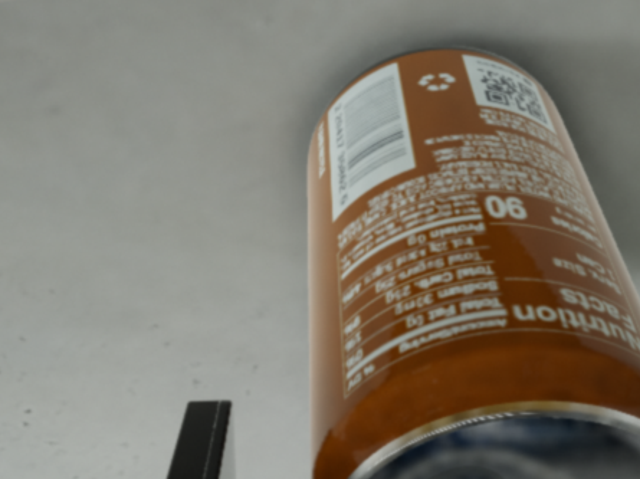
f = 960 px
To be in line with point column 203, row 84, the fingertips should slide 2.0 inches to the left.
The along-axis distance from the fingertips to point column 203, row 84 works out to 2.1 inches.
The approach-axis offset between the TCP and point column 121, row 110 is 2.2 inches.
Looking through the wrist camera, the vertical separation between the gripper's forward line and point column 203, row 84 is 2.1 inches up.
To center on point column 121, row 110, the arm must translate left.
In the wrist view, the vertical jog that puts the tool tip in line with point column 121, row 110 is 1.8 inches up.
